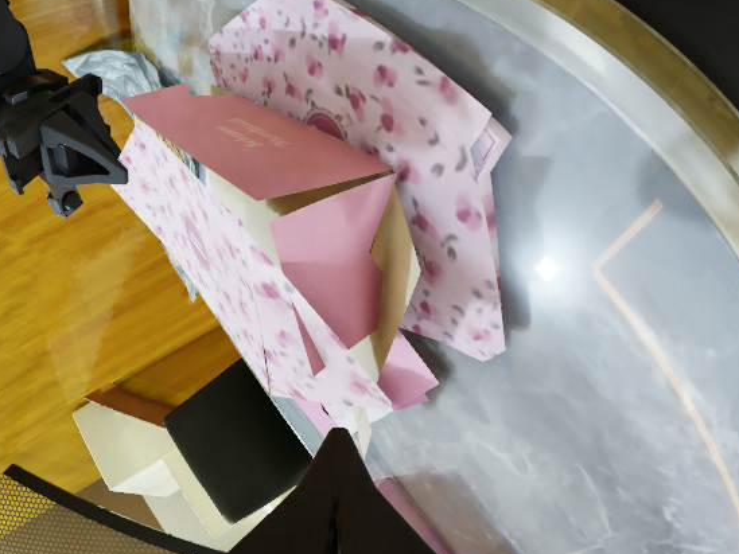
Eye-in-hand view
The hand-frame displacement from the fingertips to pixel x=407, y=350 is 1.5 inches right, 1.4 inches down and 4.4 inches forward.
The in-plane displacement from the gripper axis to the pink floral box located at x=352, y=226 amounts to 0.1 inches right and 1.8 inches up.
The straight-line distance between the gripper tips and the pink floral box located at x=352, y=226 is 3.3 inches.
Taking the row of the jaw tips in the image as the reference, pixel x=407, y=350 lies above it.
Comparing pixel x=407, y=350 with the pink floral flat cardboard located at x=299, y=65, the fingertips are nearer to pixel x=407, y=350.
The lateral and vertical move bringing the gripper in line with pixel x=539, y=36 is 2.4 inches right and 4.8 inches up.
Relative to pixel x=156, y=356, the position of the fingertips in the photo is lower.
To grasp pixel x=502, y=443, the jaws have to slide right.
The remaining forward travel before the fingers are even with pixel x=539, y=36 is 1.6 inches.
